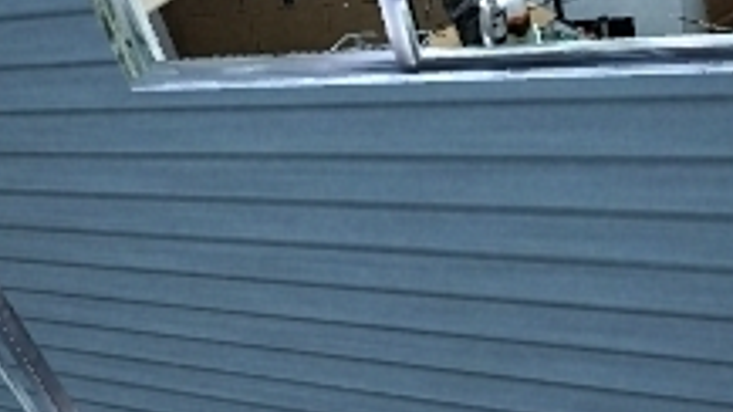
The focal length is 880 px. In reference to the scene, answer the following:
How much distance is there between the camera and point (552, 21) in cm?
317.8

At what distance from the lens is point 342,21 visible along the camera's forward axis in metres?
4.23

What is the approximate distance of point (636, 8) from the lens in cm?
350.7

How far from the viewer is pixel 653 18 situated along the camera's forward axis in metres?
3.50

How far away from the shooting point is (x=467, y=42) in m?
3.09

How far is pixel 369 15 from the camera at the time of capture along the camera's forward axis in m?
4.14
